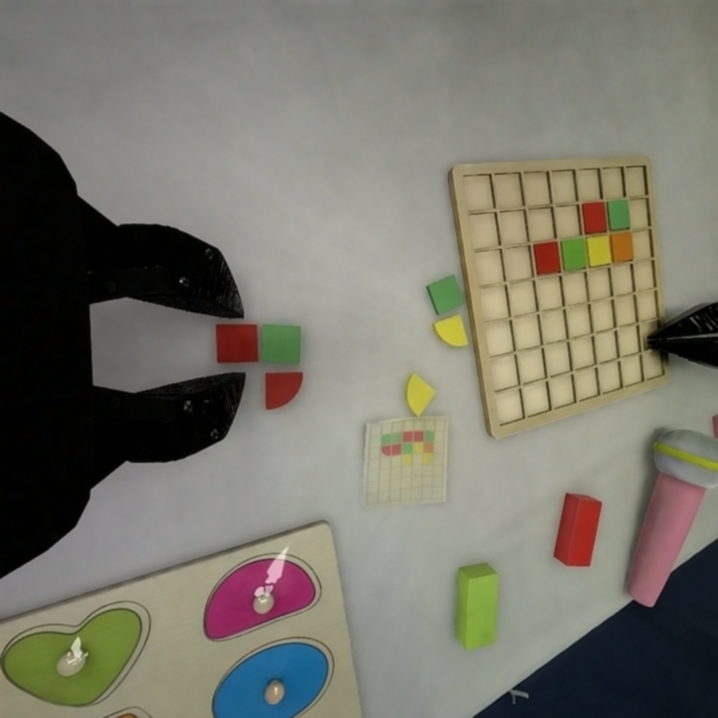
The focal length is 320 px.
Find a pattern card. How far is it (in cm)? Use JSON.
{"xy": [410, 470], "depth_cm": 25.1}
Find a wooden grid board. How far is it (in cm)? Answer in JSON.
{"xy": [538, 351], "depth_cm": 27.8}
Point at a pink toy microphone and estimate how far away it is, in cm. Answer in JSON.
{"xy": [685, 489], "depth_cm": 29.6}
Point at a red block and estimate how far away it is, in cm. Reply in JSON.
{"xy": [583, 527], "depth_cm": 28.8}
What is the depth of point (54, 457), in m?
0.063
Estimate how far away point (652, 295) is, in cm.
31.5
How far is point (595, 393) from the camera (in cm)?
29.9
